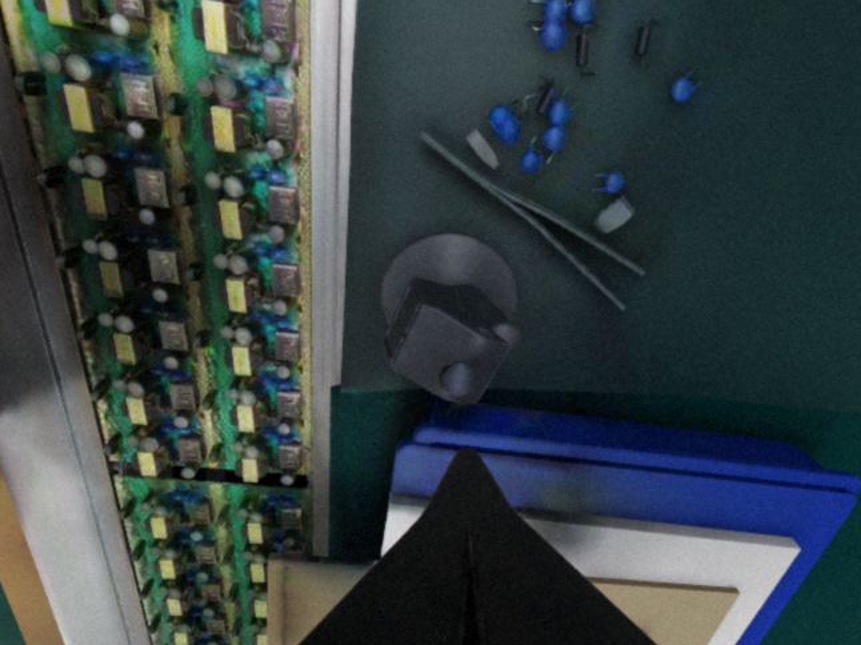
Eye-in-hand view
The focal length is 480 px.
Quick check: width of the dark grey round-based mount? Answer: I'd put it at 5.3 cm.
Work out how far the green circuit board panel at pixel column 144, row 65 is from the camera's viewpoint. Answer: About 16.5 cm.
